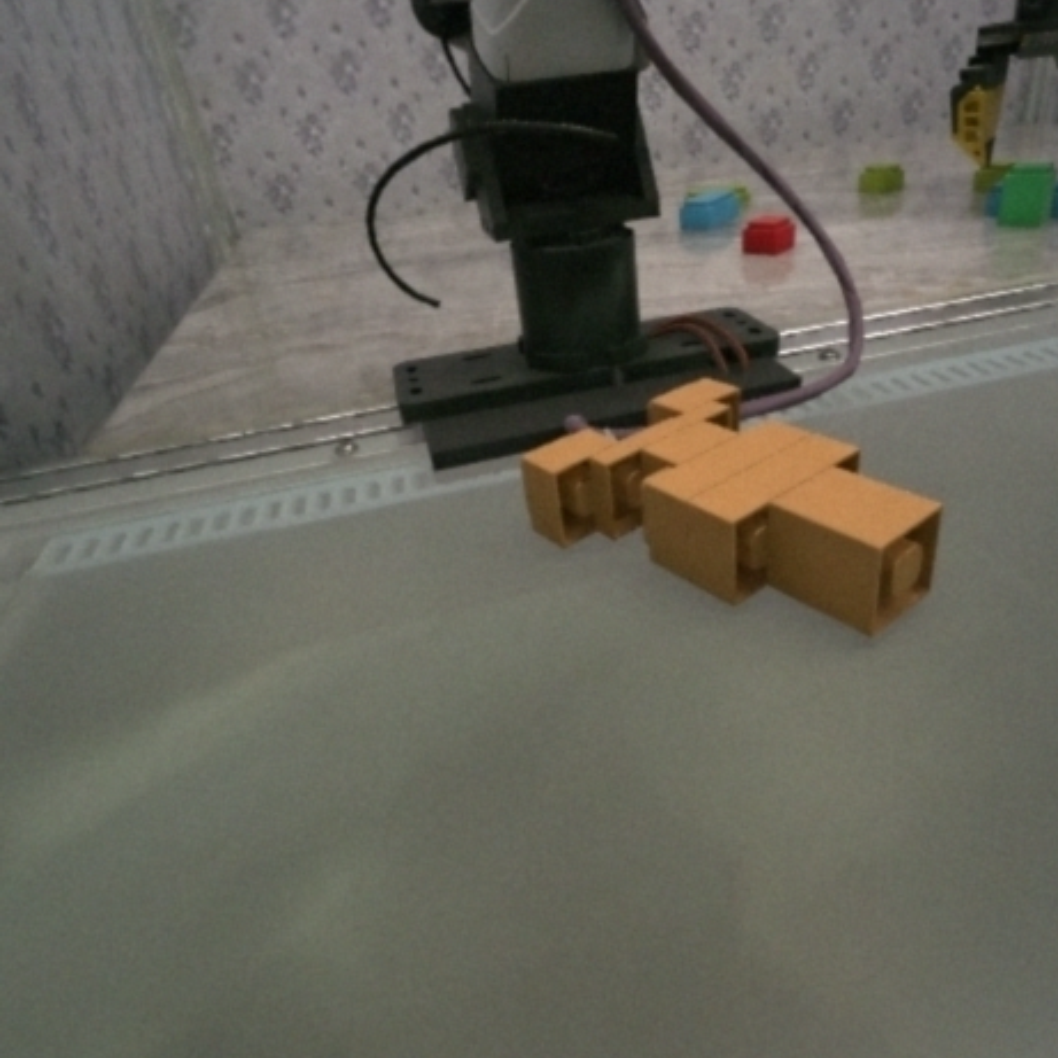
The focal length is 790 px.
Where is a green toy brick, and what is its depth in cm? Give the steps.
Position in the image: (1022, 193)
Opposite edges: (1003, 191), (1053, 199)
Apparent size = √((1053 - 1003)² + (199 - 191)²) = 51 px
Real size ≈ 3.8 cm
Distance from the camera = focal length × real size / apparent size = 790 × 3.8 / 51 = 58.9 cm
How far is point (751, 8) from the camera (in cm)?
107.8
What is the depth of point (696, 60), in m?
1.093
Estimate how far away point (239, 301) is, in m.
0.683
